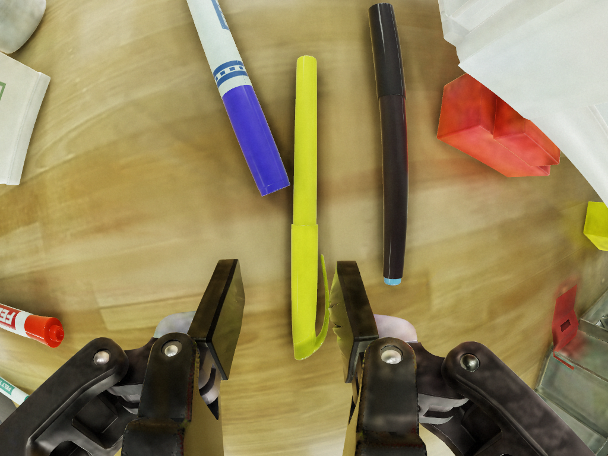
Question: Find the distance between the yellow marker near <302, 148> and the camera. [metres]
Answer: 0.103 m

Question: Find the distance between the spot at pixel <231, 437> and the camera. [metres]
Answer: 0.127 m

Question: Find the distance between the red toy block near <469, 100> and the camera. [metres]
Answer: 0.093 m

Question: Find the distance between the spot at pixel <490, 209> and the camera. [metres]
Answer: 0.129 m

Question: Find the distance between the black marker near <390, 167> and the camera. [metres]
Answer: 0.108 m

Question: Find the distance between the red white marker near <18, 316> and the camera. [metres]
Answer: 0.089 m

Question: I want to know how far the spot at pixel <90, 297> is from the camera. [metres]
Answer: 0.108 m

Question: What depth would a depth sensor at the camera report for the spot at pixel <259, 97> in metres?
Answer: 0.108 m

